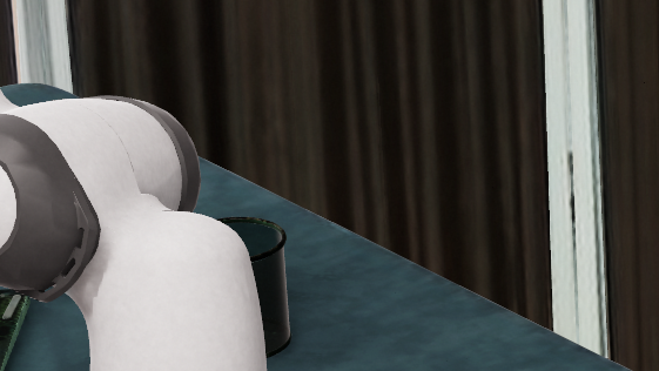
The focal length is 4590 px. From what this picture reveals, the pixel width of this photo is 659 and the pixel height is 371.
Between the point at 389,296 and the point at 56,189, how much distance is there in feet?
3.624

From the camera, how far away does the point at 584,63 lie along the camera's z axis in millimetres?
4225

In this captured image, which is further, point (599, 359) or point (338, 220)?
point (338, 220)

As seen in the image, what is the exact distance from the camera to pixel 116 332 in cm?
280.7

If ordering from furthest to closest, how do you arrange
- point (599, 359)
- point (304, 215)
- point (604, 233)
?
point (604, 233) → point (304, 215) → point (599, 359)

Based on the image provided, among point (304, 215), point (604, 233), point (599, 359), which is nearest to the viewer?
point (599, 359)

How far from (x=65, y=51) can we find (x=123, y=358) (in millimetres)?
1740

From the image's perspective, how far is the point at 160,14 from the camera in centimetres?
445.6

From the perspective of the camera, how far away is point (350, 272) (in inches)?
154.02

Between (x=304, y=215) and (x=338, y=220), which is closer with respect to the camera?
(x=304, y=215)

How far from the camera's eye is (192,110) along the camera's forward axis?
448.4 cm

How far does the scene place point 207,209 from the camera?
4057 mm

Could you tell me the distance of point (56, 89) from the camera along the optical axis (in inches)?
170.94

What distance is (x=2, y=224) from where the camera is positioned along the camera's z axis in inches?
109.36

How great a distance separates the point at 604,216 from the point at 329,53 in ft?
1.028

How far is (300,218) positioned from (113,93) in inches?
21.48

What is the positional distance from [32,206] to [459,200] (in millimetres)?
1621

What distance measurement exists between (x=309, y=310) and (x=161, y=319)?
105.7 centimetres

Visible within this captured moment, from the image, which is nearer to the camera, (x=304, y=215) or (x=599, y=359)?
(x=599, y=359)

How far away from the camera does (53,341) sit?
3.824m

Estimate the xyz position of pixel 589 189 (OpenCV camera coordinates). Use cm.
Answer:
(24.1, 0.4, 427.6)

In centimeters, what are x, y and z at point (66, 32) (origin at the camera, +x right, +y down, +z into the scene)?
(-25.9, -15.1, 451.5)

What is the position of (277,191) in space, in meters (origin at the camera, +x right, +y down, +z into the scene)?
(-0.050, 0.006, 4.470)
